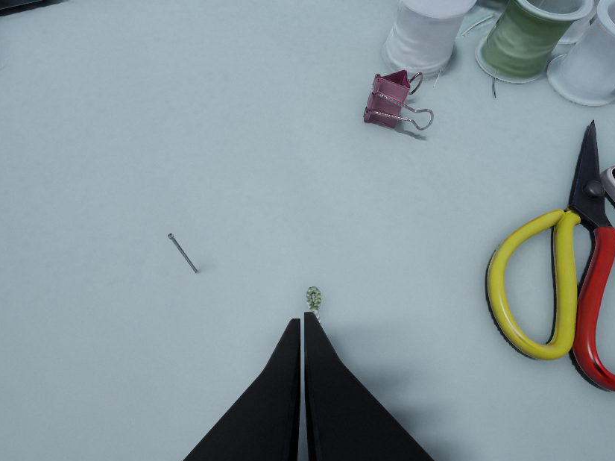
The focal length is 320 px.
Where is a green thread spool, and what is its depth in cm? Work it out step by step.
Pixel: (513, 41)
Endpoints: (501, 15), (550, 53)
Size in the image = √((550 - 501)² + (53 - 15)²) = 62 px
Actual size ≈ 4.2 cm
Depth = focal length · actual size / size in the image = 320 · 4.2 / 62 = 21.7 cm
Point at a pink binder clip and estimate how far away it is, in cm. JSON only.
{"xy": [390, 107], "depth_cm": 19.8}
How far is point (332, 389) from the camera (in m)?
0.063
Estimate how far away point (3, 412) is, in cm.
14.8
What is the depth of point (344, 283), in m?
0.172
